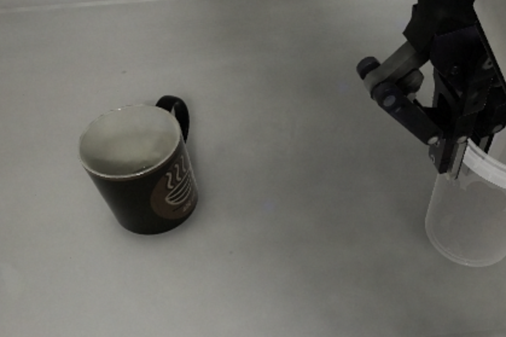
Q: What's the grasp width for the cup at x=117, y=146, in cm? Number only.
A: 8.6
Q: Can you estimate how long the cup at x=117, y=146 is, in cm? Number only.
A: 12.4
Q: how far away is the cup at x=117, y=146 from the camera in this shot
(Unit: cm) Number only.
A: 44.0
